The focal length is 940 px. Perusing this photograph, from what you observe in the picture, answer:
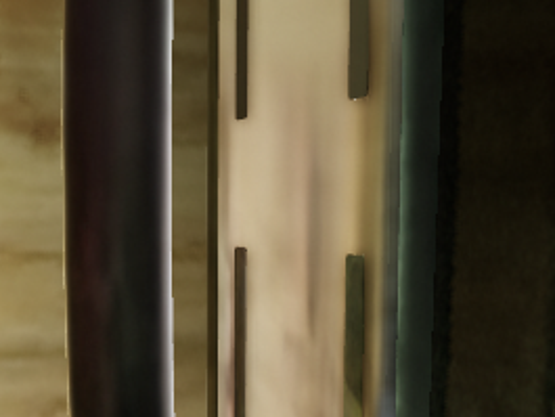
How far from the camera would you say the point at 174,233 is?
0.320 metres

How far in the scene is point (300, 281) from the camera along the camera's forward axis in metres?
0.254

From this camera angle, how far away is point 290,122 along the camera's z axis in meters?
0.259

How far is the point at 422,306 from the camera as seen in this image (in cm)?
22.8

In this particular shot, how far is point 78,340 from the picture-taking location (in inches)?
8.65

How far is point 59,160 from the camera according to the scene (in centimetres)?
42.5

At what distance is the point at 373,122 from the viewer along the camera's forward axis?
0.228 m

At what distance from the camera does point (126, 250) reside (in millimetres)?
219

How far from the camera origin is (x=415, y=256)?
0.744 ft
